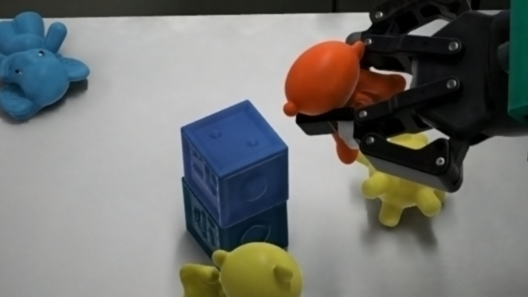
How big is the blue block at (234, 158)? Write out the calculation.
True size ≈ 7.4 cm
Edges: (214, 113), (258, 213)
Size in pixels = √((258 - 214)² + (213 - 113)²) = 109 px
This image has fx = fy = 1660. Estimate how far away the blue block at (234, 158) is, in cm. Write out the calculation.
Distance from the camera = focal length × true size / size in pixels = 1660 × 7.4 / 109 = 112.7 cm
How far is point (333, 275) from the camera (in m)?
1.156
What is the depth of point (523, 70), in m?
0.856
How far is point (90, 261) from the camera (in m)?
1.166
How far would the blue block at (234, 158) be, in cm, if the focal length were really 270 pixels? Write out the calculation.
Distance from the camera = focal length × true size / size in pixels = 270 × 7.4 / 109 = 18.3 cm
